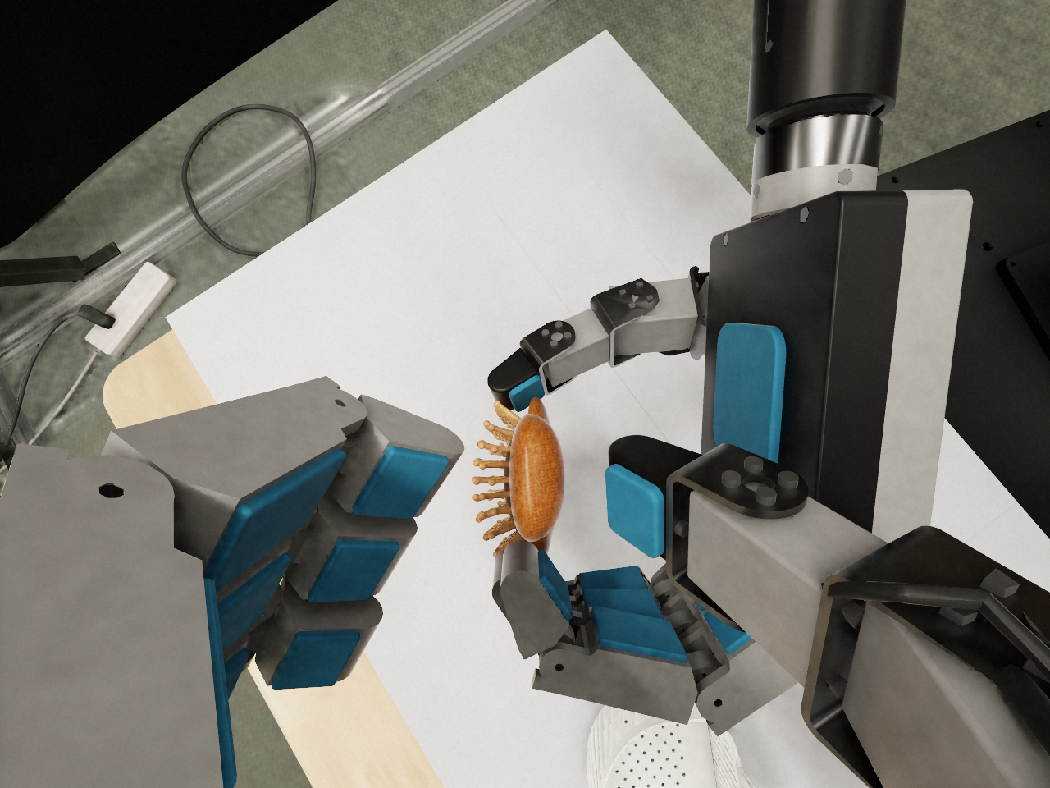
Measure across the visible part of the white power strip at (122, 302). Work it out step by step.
True size: about 20.9 cm
Edge pixels: (91, 343), (152, 264)
Apparent size = sqrt((152 - 91)^2 + (343 - 264)^2) = 100 px
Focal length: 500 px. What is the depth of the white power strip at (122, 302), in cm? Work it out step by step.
Depth = focal length * true size / apparent size = 500 * 20.9 / 100 = 104.5 cm
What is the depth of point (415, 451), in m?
0.130
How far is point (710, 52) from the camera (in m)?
1.154
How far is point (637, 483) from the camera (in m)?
0.125
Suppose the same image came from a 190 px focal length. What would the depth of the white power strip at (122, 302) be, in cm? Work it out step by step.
Depth = focal length * true size / apparent size = 190 * 20.9 / 100 = 39.7 cm
